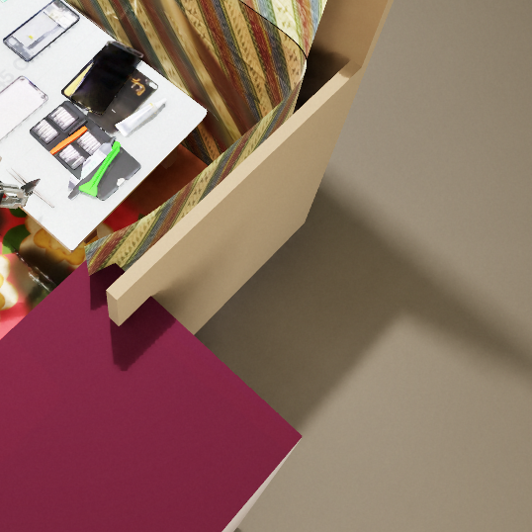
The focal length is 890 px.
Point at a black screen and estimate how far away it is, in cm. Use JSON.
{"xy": [95, 98], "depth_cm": 170.4}
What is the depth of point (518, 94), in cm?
212.1
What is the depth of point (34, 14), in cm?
178.9
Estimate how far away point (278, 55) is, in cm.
144.0
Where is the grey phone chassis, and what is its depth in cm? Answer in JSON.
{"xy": [44, 32], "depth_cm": 176.9}
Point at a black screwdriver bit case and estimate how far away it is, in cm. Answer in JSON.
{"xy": [68, 115], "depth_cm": 168.7}
